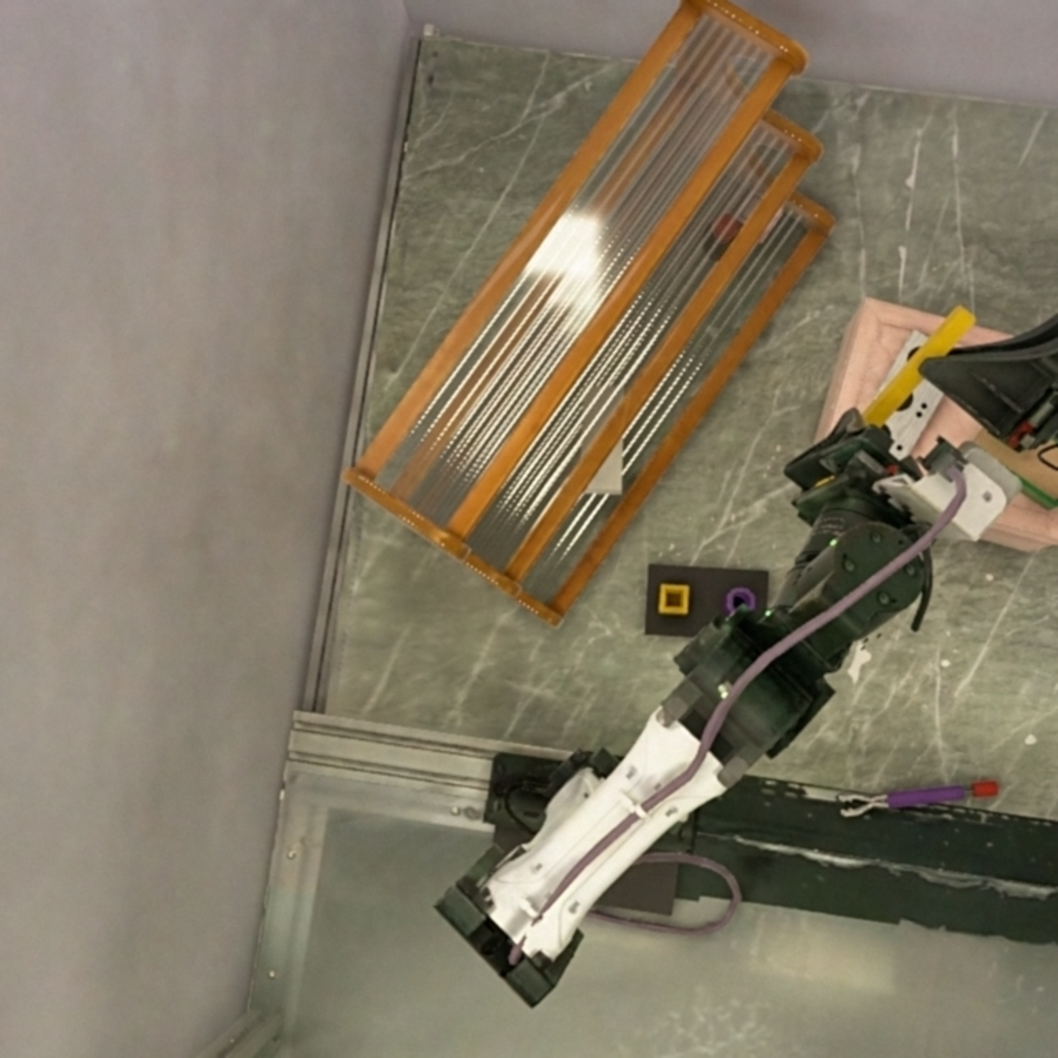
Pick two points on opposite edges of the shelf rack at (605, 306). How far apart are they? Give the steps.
Actual span: about 49.4 cm
Edges: (447, 554), (799, 44)
Span in the image = sqrt((799 - 447)^2 + (554 - 44)^2) = 620 px
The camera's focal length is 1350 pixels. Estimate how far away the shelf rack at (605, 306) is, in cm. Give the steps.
Distance = focal length * actual span / span in the image = 1350 * 49.4 / 620 = 107.6 cm
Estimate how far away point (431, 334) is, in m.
1.384
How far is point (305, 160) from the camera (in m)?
1.141
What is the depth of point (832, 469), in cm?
91.1
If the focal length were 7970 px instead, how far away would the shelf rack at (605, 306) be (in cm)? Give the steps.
Distance = focal length * actual span / span in the image = 7970 * 49.4 / 620 = 635.0 cm
